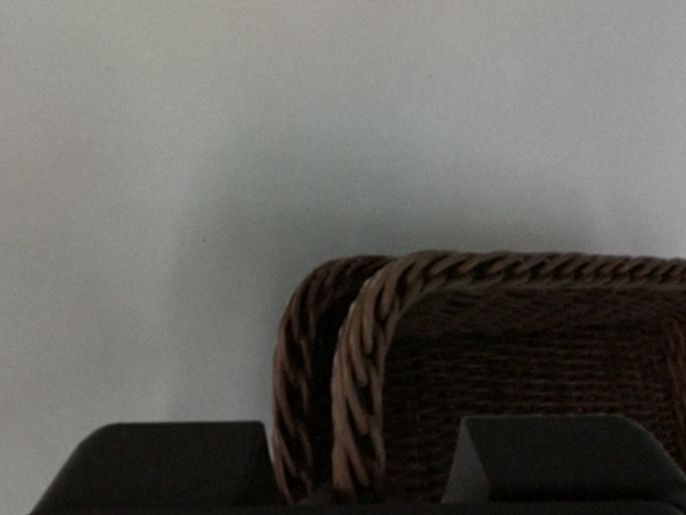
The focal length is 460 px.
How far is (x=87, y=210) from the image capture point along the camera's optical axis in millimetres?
202

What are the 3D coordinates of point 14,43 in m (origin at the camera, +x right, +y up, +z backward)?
(-0.140, 0.091, -0.195)

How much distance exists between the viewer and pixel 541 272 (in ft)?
0.551

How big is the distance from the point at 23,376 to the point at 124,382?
37 millimetres

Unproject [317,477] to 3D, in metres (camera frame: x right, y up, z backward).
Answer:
(-0.012, -0.104, -0.220)

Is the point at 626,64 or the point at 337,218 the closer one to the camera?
the point at 337,218

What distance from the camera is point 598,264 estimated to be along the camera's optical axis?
0.179m

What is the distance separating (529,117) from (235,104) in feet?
0.718

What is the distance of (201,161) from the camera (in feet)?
0.741

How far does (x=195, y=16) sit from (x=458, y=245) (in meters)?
0.198

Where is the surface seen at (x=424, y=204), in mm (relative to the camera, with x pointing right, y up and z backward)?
(51, 33, -285)

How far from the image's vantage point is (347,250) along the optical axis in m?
0.258

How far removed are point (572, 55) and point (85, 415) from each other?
410 mm

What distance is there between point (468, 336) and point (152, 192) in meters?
0.167

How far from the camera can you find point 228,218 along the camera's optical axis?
0.752 feet

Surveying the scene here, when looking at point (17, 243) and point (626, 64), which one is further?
point (626, 64)

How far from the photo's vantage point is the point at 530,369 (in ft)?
0.790

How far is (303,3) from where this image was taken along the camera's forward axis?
26.0 centimetres

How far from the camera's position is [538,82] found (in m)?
0.345

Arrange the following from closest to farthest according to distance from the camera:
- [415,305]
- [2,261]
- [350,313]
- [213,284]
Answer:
[350,313] → [415,305] → [2,261] → [213,284]

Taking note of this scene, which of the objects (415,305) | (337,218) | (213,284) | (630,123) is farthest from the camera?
(630,123)

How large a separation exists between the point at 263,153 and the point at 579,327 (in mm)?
201

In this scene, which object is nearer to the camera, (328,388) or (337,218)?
(328,388)
